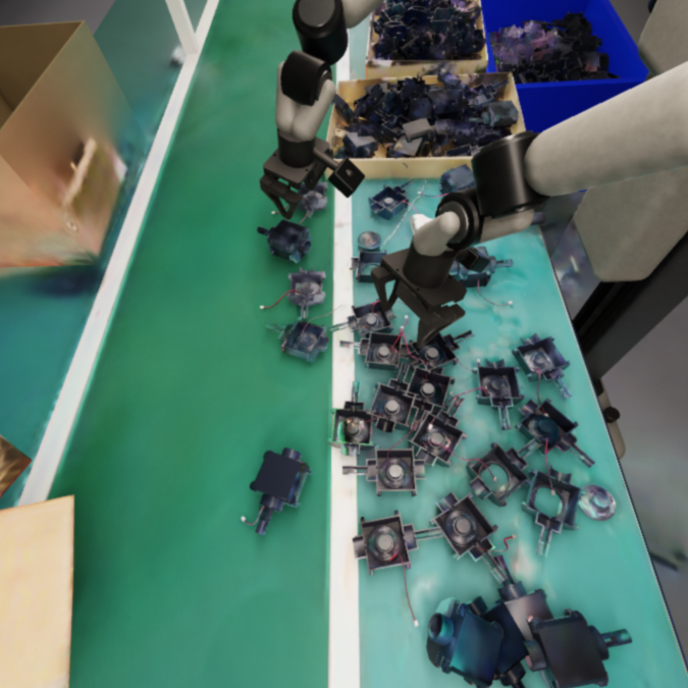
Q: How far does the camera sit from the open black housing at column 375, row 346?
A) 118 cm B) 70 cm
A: B)
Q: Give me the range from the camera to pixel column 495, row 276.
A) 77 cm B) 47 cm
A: A)
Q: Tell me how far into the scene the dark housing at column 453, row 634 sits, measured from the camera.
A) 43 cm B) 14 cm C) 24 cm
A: A)
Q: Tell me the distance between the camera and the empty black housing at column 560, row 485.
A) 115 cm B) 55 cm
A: B)
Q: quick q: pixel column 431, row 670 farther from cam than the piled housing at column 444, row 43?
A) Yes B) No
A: B)
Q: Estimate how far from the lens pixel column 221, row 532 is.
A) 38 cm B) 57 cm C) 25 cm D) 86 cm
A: B)
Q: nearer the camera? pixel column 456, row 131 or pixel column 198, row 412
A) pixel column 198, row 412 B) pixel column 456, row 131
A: A)
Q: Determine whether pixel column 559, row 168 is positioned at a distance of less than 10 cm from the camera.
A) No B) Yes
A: A)
